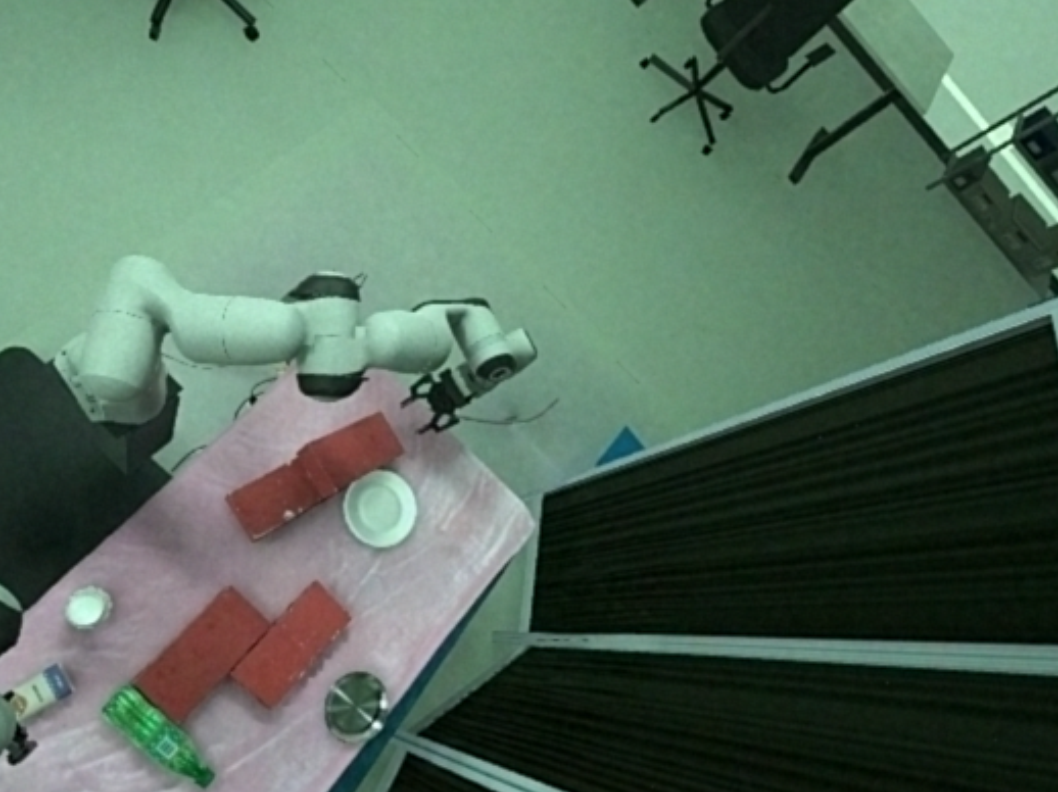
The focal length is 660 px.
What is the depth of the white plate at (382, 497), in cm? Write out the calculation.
Physical size: about 17.5 cm
Edges: (354, 534), (406, 483)
Size in pixels = sqrt((406 - 354)^2 + (534 - 483)^2) = 73 px
Depth = focal length * physical size / size in pixels = 660 * 17.5 / 73 = 158.2 cm
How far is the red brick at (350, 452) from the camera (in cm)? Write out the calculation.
Physical size: about 11.8 cm
Edges: (337, 428), (363, 475)
Size in pixels = sqrt((363 - 337)^2 + (475 - 428)^2) = 54 px
Depth = focal length * physical size / size in pixels = 660 * 11.8 / 54 = 144.2 cm
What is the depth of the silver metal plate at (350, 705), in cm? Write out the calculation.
Physical size: about 13.5 cm
Edges: (324, 707), (388, 707)
Size in pixels = 388 - 324 = 64 px
Depth = focal length * physical size / size in pixels = 660 * 13.5 / 64 = 139.2 cm
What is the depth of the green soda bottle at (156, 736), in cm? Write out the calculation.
Physical size: about 22.1 cm
Edges: (112, 697), (202, 777)
Size in pixels = sqrt((202 - 112)^2 + (777 - 697)^2) = 120 px
Depth = focal length * physical size / size in pixels = 660 * 22.1 / 120 = 121.6 cm
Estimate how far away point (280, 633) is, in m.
1.323
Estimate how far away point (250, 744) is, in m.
1.292
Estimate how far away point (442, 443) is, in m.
1.661
